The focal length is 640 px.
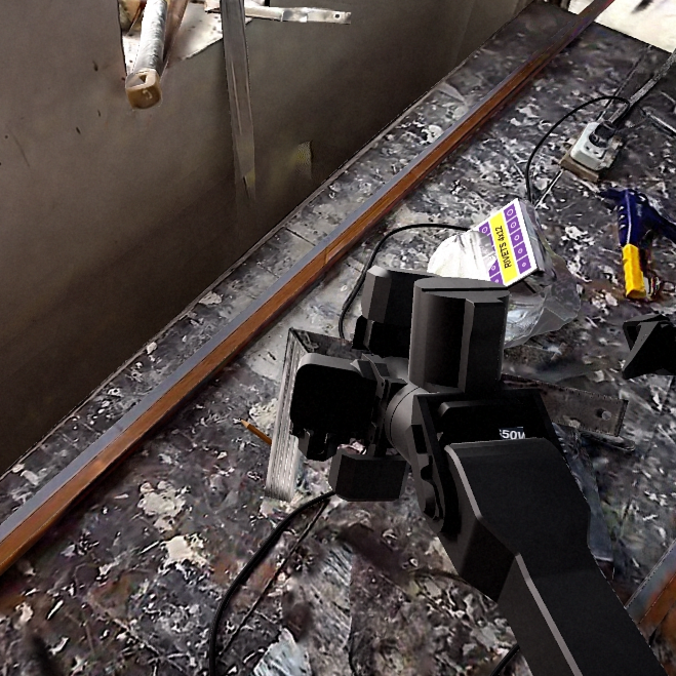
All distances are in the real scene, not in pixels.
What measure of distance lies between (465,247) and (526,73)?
2.052 feet

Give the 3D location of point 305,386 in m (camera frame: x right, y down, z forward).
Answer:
(-0.023, 0.034, 0.447)

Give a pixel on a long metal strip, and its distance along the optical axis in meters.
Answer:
(54,499), 0.629 meters

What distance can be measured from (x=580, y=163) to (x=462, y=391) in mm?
901

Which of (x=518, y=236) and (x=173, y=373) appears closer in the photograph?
(x=173, y=373)

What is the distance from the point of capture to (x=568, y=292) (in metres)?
0.842

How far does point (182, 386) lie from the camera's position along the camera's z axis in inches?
28.65

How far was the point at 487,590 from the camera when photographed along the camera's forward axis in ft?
1.028

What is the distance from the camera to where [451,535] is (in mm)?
334

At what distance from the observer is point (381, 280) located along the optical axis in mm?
465

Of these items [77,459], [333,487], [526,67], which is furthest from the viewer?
[526,67]

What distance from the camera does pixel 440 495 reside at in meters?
0.329

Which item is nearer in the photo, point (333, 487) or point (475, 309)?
point (475, 309)

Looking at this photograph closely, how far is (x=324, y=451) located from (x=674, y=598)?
0.470 metres

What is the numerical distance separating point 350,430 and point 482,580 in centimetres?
16.2

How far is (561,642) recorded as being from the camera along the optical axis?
10.21 inches

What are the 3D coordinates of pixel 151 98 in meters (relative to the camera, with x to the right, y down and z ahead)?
(-0.201, -0.257, 0.686)

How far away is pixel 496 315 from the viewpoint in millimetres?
352

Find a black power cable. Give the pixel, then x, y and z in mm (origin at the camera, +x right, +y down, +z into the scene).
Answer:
(242, 572), at (-94, 231, 629)
